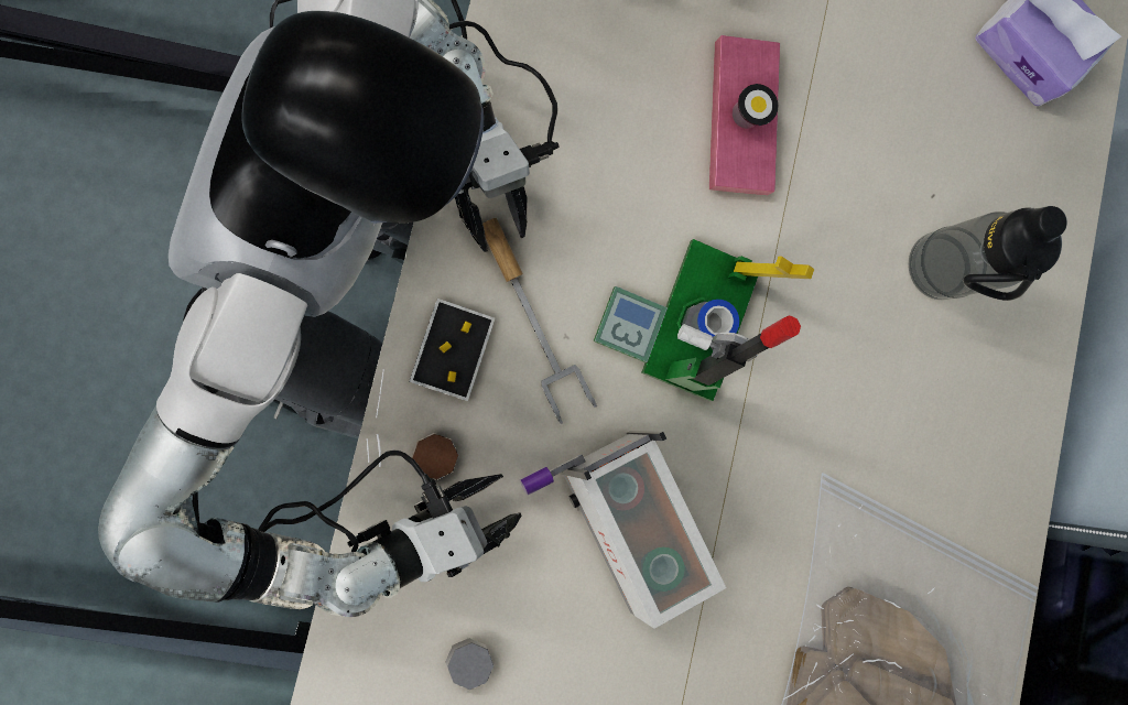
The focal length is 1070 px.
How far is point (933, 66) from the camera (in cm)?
126.1
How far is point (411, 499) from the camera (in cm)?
110.8
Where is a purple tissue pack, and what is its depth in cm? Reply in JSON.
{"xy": [1039, 53], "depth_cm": 121.6}
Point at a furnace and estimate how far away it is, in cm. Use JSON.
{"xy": [648, 543], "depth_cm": 106.0}
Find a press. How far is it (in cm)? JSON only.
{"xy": [715, 278], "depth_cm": 117.7}
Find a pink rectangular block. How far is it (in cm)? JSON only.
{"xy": [755, 151], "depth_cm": 118.5}
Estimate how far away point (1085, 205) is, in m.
1.29
